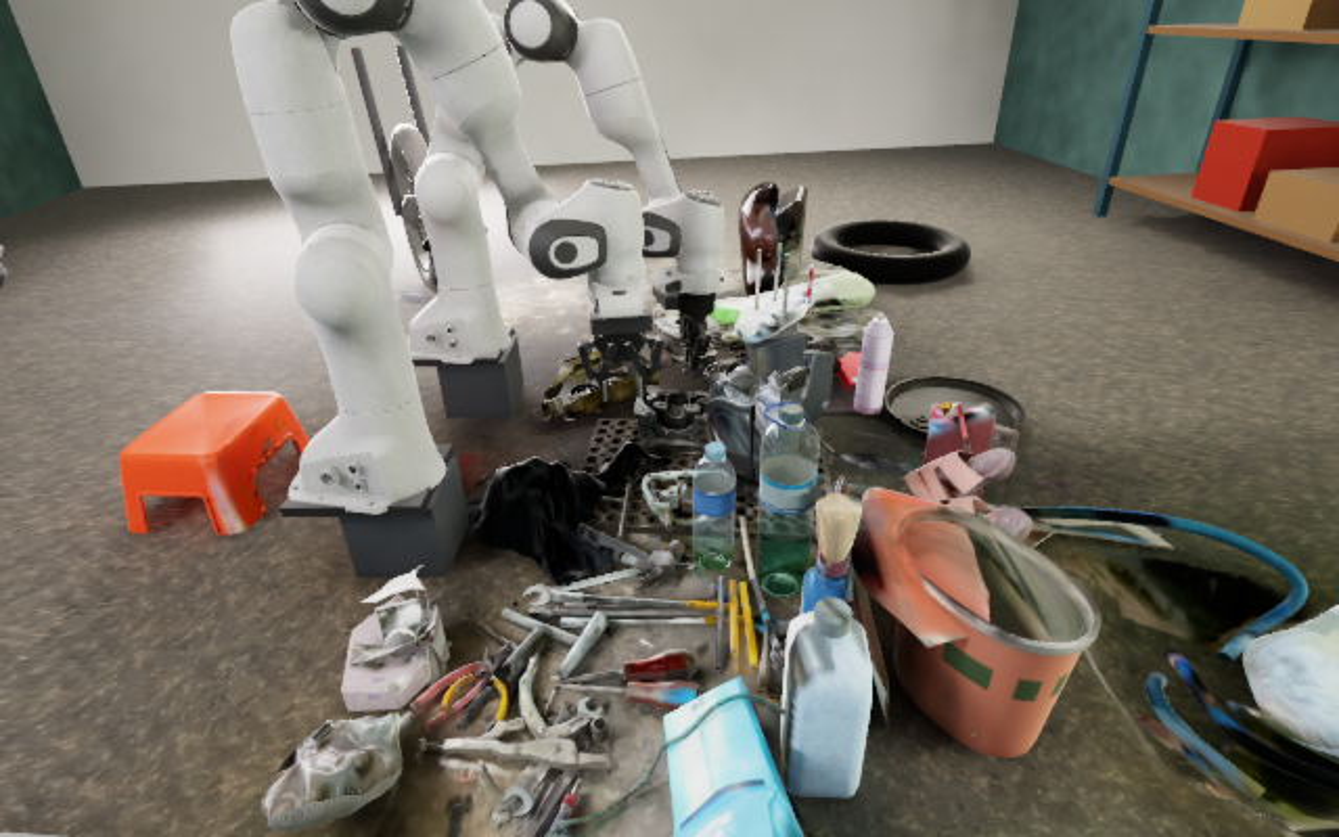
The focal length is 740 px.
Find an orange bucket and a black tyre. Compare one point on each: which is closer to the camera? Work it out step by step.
Orange bucket: at (1053, 624), depth ≈ 83.8 cm
Black tyre: at (940, 266), depth ≈ 218.6 cm
Comparison: 83.8 < 218.6
Closer to the camera: orange bucket
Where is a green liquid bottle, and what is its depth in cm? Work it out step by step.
Location: (789, 494)
Edge pixels: (759, 499), (813, 501)
Size in the image = √((813 - 759)² + (501 - 499)²) = 54 px
True size ≈ 7.2 cm
Distance = focal length × true size / size in the image = 740 × 7.2 / 54 = 98.7 cm
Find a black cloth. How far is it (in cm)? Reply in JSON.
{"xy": [555, 505], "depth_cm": 118.1}
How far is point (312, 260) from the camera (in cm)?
85.8
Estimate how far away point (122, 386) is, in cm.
176.1
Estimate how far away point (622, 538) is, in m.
1.218
